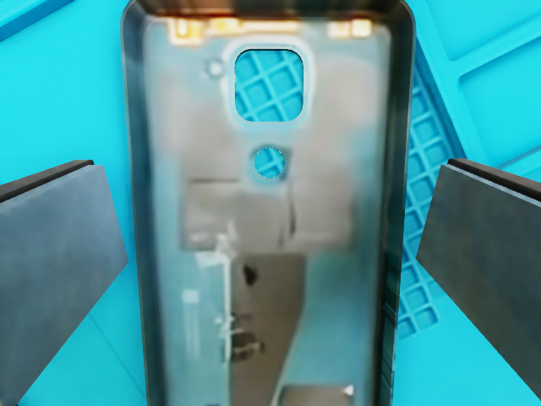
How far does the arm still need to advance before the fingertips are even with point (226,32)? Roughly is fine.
Point (226,32): 1 inch.
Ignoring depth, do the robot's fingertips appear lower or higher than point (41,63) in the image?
The robot's fingertips are lower in the image.
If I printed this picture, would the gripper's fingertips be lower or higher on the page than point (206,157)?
In the picture, the gripper's fingertips appear lower than point (206,157).
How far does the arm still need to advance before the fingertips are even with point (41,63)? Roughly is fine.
Point (41,63): 1 inch.
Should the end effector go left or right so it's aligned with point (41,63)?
Left, I think.
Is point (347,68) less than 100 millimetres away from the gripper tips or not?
yes
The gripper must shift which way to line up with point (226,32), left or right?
Confirmed: left.
